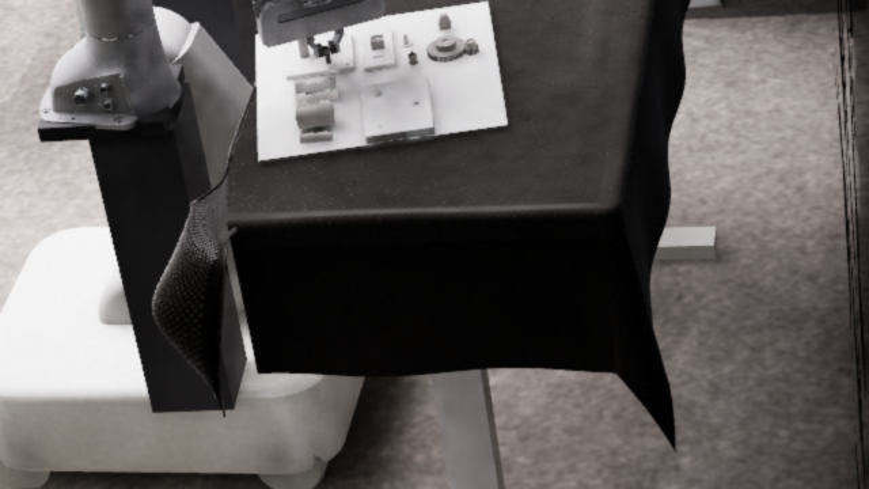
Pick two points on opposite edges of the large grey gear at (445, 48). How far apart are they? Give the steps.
Real size ~ 6.1 cm
Opposite edges: (426, 48), (464, 48)
Apparent size = 464 - 426 = 38 px
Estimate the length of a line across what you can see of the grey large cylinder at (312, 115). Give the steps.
Real size ~ 6.0 cm
Opposite edges: (294, 118), (333, 112)
Apparent size = sqrt((333 - 294)**2 + (118 - 112)**2) = 39 px
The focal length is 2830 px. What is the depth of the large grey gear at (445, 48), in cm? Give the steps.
Distance from the camera = focal length * real size / apparent size = 2830 * 6.1 / 38 = 454.3 cm
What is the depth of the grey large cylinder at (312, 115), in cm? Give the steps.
Distance from the camera = focal length * real size / apparent size = 2830 * 6.0 / 39 = 435.4 cm
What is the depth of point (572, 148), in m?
4.22
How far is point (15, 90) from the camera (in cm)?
615.2
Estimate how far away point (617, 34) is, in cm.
446.6
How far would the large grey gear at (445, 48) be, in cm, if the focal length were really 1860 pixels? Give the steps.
Distance from the camera = focal length * real size / apparent size = 1860 * 6.1 / 38 = 298.6 cm
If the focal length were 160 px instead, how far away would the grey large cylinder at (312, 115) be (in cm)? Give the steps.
Distance from the camera = focal length * real size / apparent size = 160 * 6.0 / 39 = 24.6 cm
